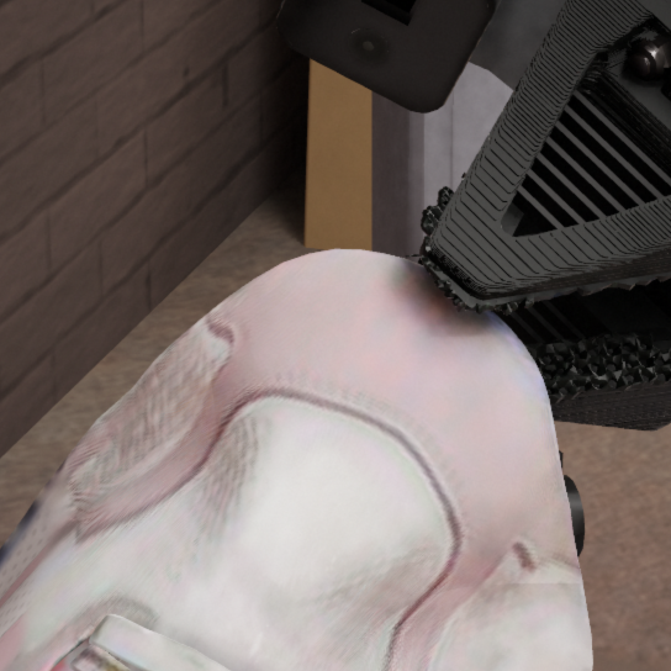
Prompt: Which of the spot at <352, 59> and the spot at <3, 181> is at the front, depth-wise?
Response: The spot at <352, 59>, by the look of it.

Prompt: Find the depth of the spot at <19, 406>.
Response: It's roughly 2.27 meters from the lens.

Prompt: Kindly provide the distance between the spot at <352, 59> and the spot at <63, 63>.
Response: Around 1.72 meters, point to point.

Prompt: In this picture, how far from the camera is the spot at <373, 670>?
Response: It's roughly 0.53 meters from the lens.

